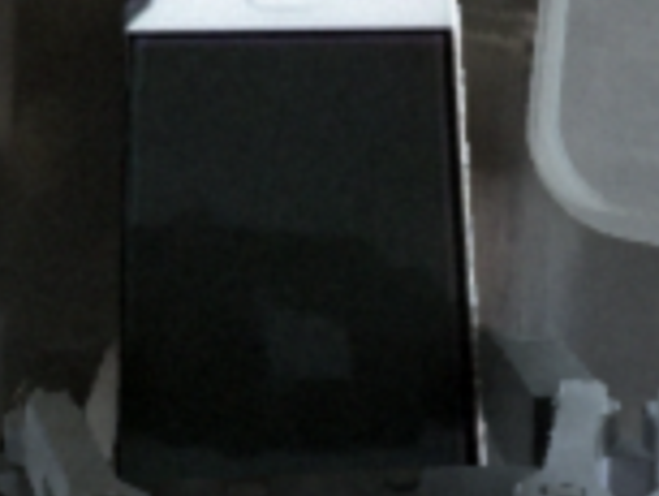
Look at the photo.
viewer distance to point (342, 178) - 0.22m
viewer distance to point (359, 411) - 0.22m
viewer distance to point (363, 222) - 0.22m
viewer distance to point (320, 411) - 0.21m
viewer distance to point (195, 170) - 0.22m
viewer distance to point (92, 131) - 0.27m
